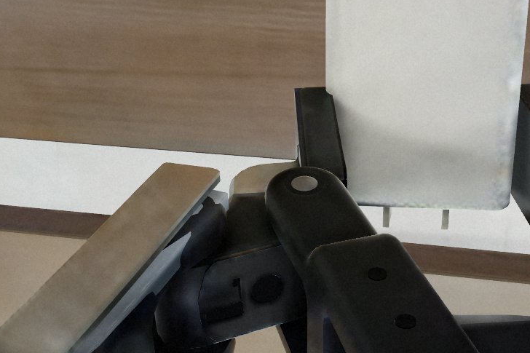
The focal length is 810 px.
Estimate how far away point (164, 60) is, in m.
0.438
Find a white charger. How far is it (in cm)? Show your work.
Position in the image: (397, 127)
Edge pixels: (326, 89), (520, 89)
Size in the image = 520 - 326 = 194 px
Actual size ≈ 3.6 cm
Distance = focal length × actual size / size in the image = 810 × 3.6 / 194 = 15.0 cm
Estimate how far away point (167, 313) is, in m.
0.121
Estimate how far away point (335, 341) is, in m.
0.103
